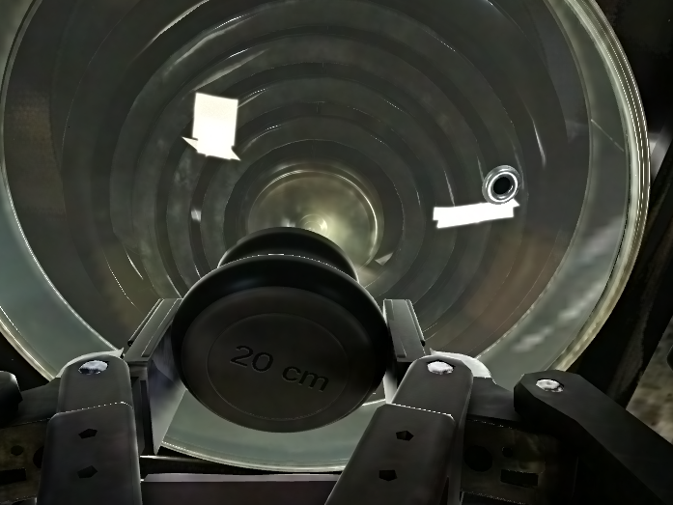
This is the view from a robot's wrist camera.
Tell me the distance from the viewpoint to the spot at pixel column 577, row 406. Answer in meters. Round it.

About 0.10 m

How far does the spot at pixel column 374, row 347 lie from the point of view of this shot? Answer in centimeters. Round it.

About 14 cm

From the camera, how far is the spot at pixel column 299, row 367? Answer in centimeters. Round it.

About 14 cm

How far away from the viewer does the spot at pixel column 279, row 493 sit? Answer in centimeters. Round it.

About 8 cm

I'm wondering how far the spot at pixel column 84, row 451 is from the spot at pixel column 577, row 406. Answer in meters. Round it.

About 0.08 m

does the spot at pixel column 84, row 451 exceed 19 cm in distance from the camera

No

